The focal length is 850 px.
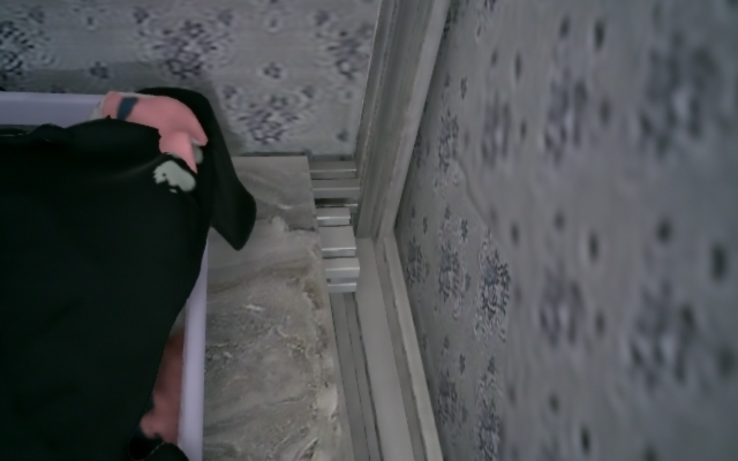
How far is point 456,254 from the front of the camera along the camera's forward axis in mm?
544

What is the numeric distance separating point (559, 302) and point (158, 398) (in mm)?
214

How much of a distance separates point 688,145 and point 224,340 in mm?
339

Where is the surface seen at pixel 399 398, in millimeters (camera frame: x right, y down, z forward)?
(21, 116, 588)

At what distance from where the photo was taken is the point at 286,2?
551 mm

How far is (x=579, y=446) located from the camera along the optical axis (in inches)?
14.88

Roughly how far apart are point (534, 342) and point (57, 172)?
284 mm

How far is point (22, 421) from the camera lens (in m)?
0.40

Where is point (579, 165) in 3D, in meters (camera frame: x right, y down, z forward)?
(0.091, -0.028, 0.367)

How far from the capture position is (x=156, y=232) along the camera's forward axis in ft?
1.48

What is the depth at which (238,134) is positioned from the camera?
0.64 m

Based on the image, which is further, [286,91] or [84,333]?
[286,91]

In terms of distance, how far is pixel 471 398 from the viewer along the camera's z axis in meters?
0.53

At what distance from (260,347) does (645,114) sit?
0.31 meters

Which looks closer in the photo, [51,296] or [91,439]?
[91,439]

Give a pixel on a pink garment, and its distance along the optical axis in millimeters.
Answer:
(166, 118), 520 millimeters

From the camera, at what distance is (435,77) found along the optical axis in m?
0.57
